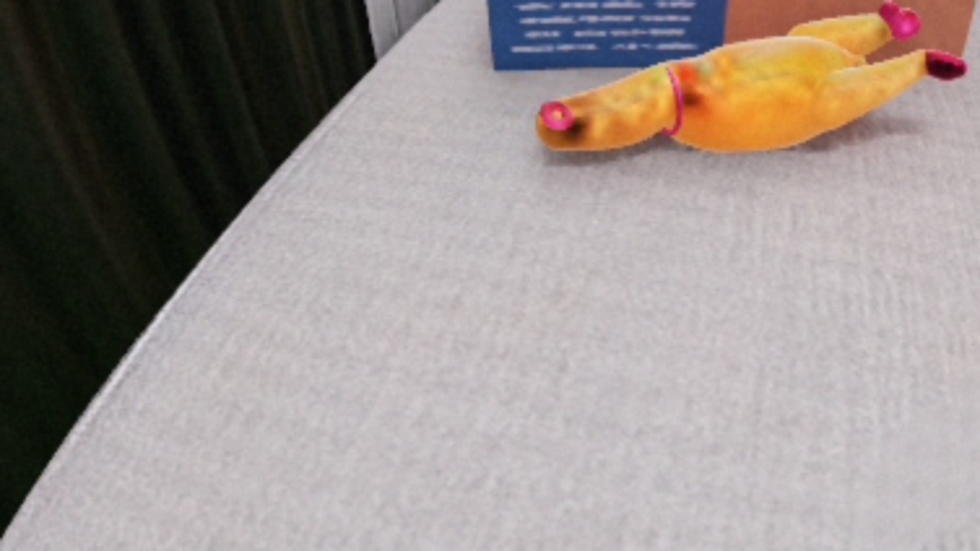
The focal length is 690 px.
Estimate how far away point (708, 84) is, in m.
0.216
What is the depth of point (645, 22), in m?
0.259
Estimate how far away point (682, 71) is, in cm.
21.7
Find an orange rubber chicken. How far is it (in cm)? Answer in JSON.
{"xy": [804, 87], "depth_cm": 21.4}
